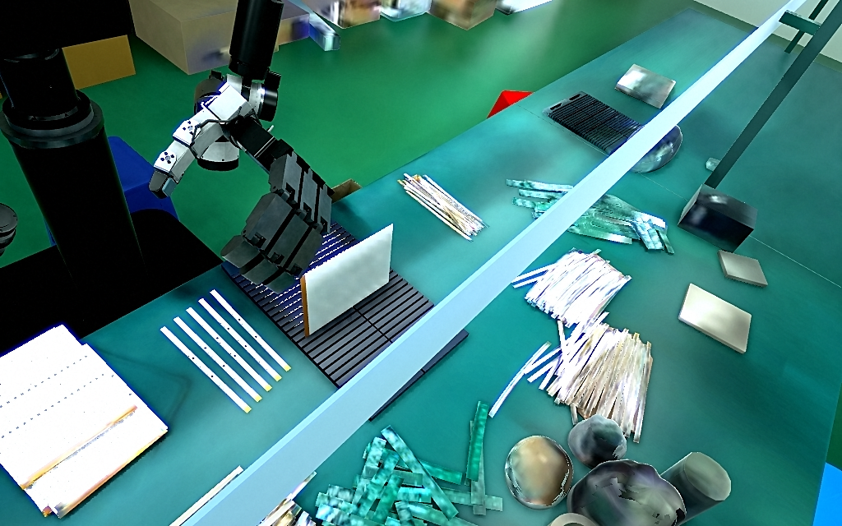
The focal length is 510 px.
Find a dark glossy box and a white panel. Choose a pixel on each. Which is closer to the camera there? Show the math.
Dark glossy box: at (716, 209), depth ≈ 140.4 cm
White panel: at (34, 383), depth ≈ 82.3 cm
Compare the depths: 82.3 < 140.4
Answer: white panel
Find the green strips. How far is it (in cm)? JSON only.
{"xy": [624, 219], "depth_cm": 142.8}
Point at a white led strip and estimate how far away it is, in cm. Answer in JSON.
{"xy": [247, 327], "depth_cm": 98.3}
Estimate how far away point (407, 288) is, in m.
1.110
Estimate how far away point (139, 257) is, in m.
1.236
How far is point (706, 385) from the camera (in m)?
1.101
